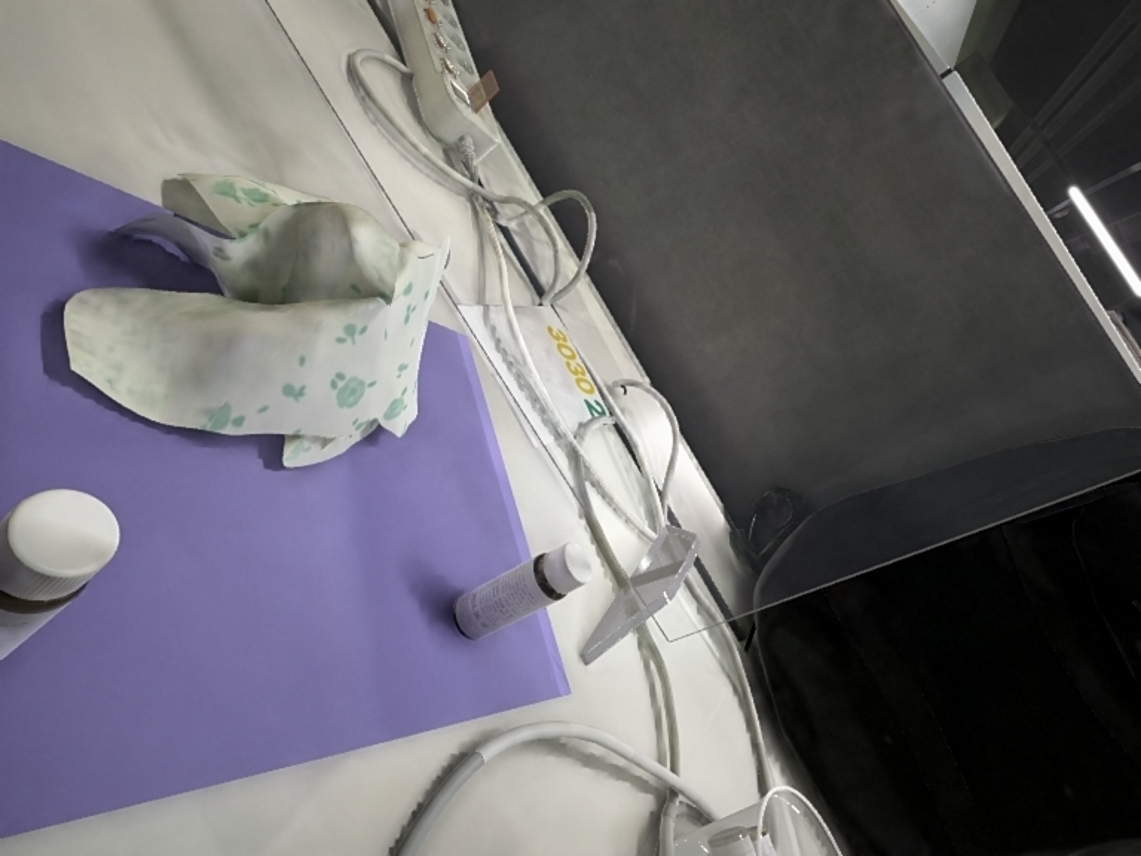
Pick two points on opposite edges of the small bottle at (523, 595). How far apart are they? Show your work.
True size ~ 2.4 cm
Edges: (510, 569), (532, 613)
Apparent size = sqrt((532 - 510)**2 + (613 - 569)**2) = 49 px
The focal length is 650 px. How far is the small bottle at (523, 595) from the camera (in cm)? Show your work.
Distance = focal length * true size / apparent size = 650 * 2.4 / 49 = 31.8 cm
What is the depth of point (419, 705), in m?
0.289
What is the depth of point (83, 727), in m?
0.192
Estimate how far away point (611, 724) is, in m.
0.395
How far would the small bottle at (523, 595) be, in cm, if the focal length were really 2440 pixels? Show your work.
Distance = focal length * true size / apparent size = 2440 * 2.4 / 49 = 119.5 cm
